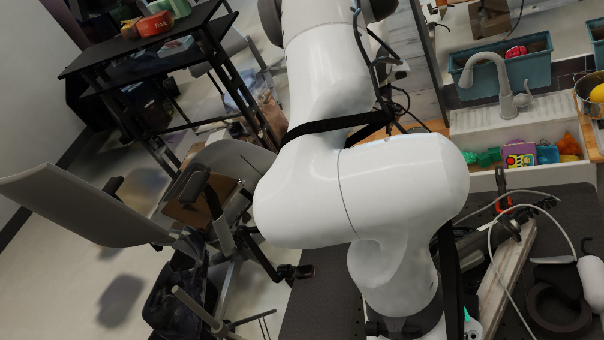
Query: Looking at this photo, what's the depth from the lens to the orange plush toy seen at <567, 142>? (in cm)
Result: 116.5
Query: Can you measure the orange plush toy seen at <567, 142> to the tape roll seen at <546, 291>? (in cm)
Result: 60.7
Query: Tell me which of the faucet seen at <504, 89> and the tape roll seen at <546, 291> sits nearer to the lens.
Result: tape roll
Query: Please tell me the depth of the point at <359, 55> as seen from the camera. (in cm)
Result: 51.4
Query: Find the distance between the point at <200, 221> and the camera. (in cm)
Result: 160.1
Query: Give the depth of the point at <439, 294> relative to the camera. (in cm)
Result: 61.0
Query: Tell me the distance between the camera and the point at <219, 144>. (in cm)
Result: 196.0
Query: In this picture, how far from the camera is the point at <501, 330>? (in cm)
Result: 71.5
